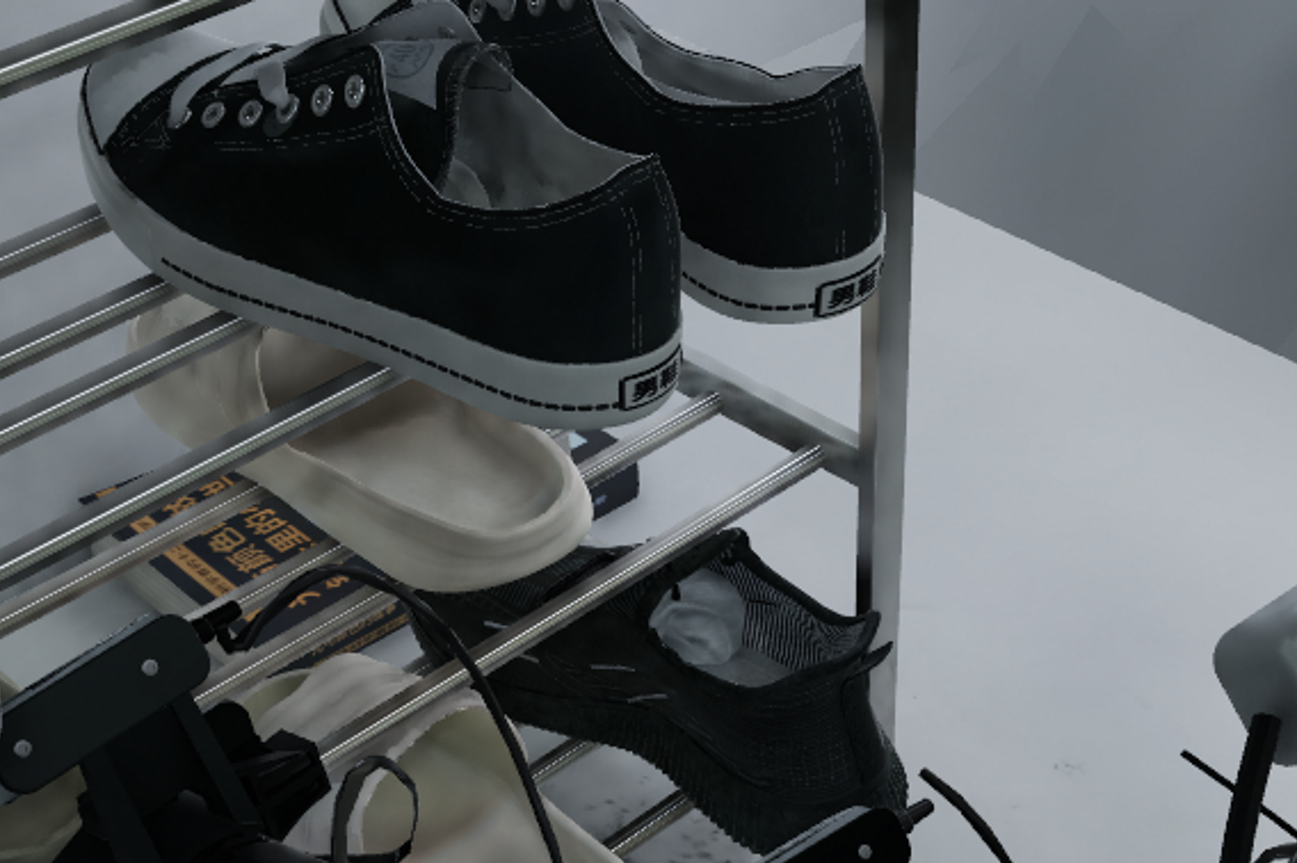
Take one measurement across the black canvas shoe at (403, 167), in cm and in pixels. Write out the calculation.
Actual size ≈ 11.5 cm
Edge pixels: (335, 346), (464, 11)
Size in the image = sqrt((464 - 335)^2 + (346 - 11)^2) = 359 px
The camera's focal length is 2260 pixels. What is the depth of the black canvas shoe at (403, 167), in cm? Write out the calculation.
Distance from the camera = focal length * actual size / size in the image = 2260 * 11.5 / 359 = 72.4 cm
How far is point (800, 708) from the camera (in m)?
0.935
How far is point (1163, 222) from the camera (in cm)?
191.7
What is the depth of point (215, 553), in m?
1.212
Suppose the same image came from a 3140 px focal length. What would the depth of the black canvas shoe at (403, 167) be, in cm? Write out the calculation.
Distance from the camera = focal length * actual size / size in the image = 3140 * 11.5 / 359 = 100.6 cm
